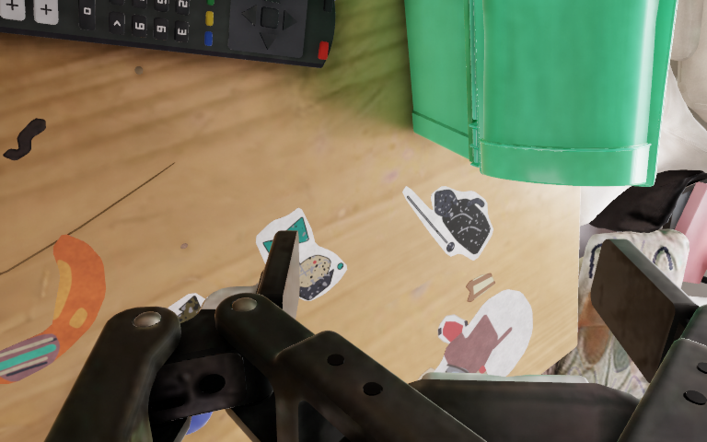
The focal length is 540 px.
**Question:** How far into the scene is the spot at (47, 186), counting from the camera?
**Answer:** It's 0.220 m away.

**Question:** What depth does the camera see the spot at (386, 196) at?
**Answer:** I'd say 0.324 m.

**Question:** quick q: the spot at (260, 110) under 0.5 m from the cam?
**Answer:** Yes.

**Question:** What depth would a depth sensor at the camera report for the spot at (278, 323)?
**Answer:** That's 0.104 m.

